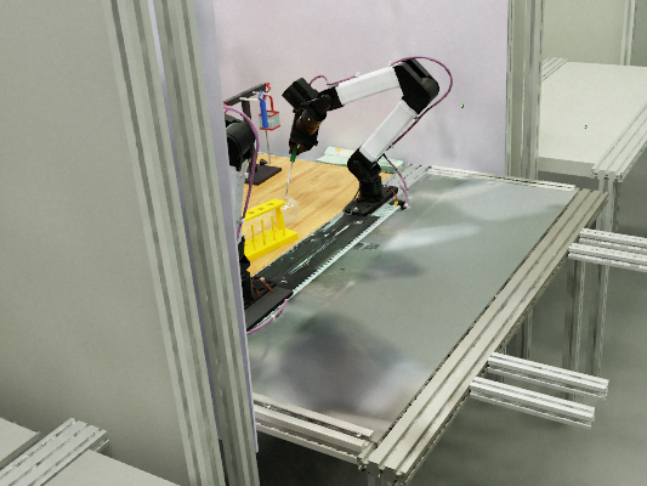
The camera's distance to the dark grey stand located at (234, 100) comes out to 7.9 feet.
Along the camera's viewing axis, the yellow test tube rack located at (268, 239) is 6.9 feet out.
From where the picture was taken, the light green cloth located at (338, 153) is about 8.7 feet away.
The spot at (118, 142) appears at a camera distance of 3.9 feet.
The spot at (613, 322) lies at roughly 10.1 feet from the camera.
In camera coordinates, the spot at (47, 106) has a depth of 4.0 feet.
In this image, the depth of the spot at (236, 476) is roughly 5.0 feet.
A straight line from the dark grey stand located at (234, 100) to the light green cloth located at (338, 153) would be 1.3 feet long.
